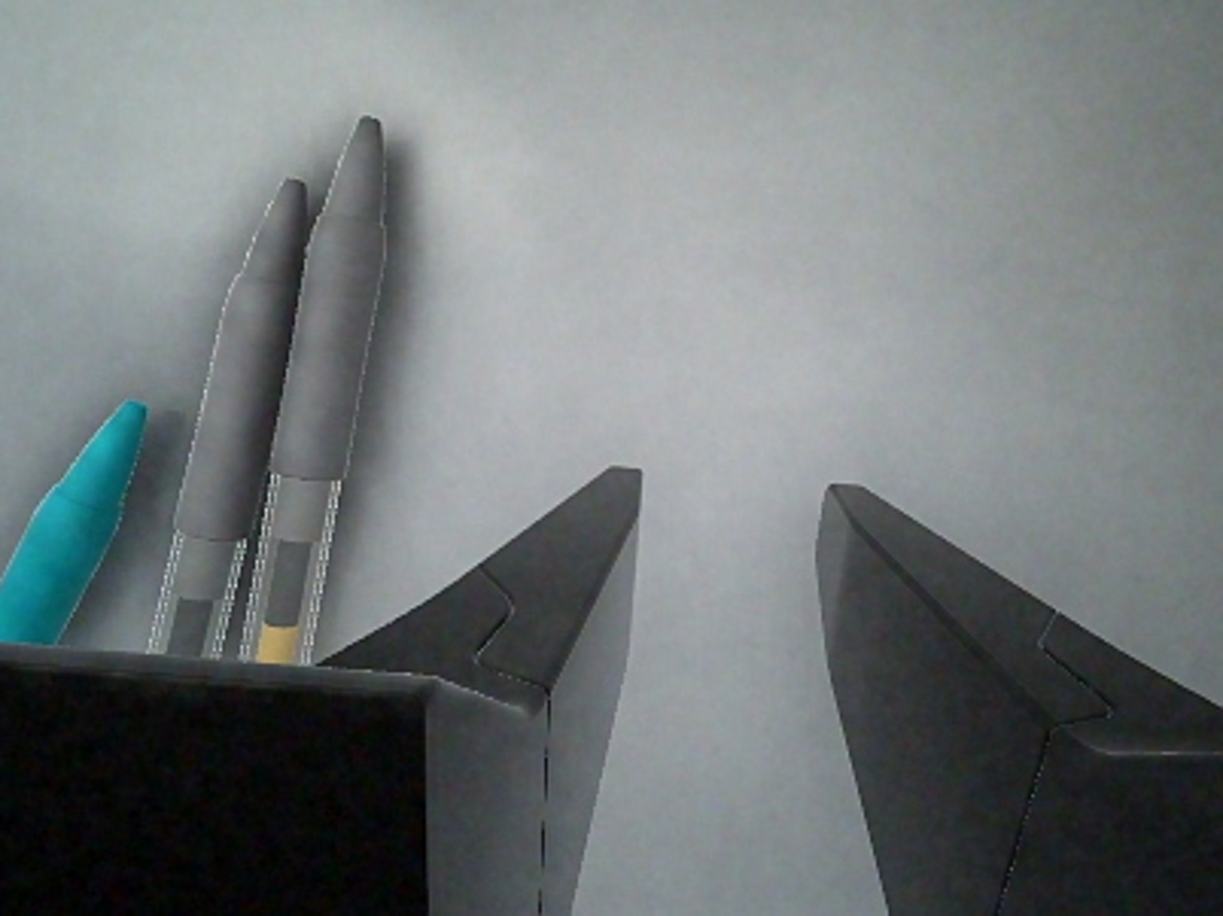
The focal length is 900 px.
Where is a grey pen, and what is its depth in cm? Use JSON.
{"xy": [278, 567], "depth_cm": 13.8}
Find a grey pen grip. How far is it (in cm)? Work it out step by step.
Position in the image: (211, 503)
Endpoints: (210, 540), (290, 180)
Size in pixels = √((290 − 210)² + (540 − 180)²) = 369 px
Physical size ≈ 5.8 cm
Distance from the camera = focal length × physical size / size in pixels = 900 × 5.8 / 369 = 14.1 cm
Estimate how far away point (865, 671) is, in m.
0.086
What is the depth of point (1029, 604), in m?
0.074
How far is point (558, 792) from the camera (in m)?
0.064
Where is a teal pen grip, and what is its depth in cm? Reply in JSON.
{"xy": [77, 534], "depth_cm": 14.0}
